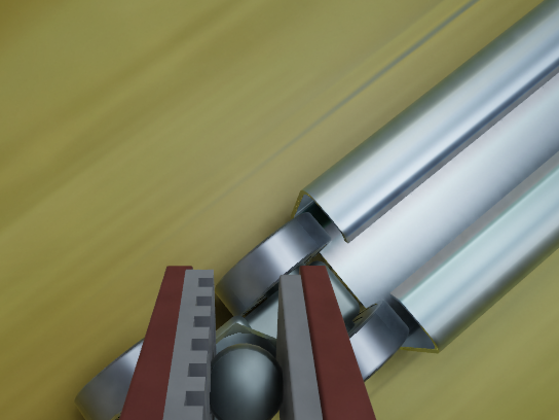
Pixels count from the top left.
How far from the camera would you say the spot at x=254, y=105 is? Round it. Tell me briefly.
Answer:
0.18 m from the camera.
Please verify whether the lens is less than 0.4 m from the spot at x=105, y=106.
Answer:
yes
The spot at x=286, y=277 — depth? Round it. Tell me briefly.
Answer:
Somewhere near 0.08 m.
Need depth of the spot at x=433, y=50 from the camera. Round it. Tell me briefly.
Answer:
Roughly 0.19 m.
How distant is the spot at x=433, y=50 from the spot at x=431, y=164? Round it. Tell me briefly.
Answer:
Looks like 0.07 m.
Estimate the camera's range to the spot at x=262, y=205. Round it. Answer in a sentence.
Answer:
I'd estimate 0.18 m.
Can you tell how far the spot at x=530, y=57 is from the camera? Round it. Tell me briefly.
Answer:
Approximately 0.15 m.
Estimate how far from the lens the spot at x=431, y=164 is. Round it. Tell me briefly.
Answer:
0.14 m.
